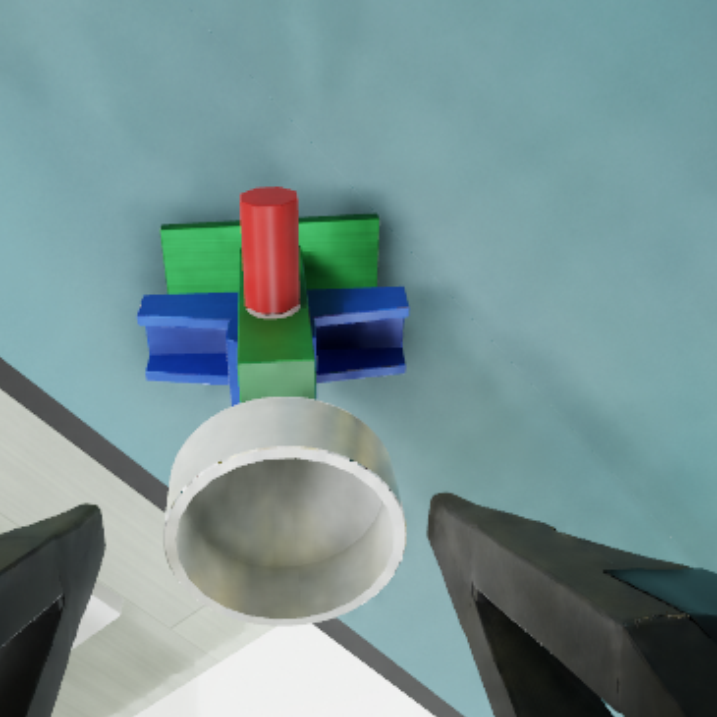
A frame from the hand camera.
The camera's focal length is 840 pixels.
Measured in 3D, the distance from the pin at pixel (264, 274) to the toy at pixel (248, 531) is 5.9 centimeters.
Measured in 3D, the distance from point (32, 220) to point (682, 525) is 24.2 centimeters.
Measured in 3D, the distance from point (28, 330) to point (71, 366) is 1.7 centimeters.
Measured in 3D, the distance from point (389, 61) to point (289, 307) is 6.9 centimeters.
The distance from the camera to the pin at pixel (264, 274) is 19.3 centimeters.
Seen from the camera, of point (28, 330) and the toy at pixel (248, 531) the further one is point (28, 330).
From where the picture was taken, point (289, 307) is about 20.0 centimeters away.
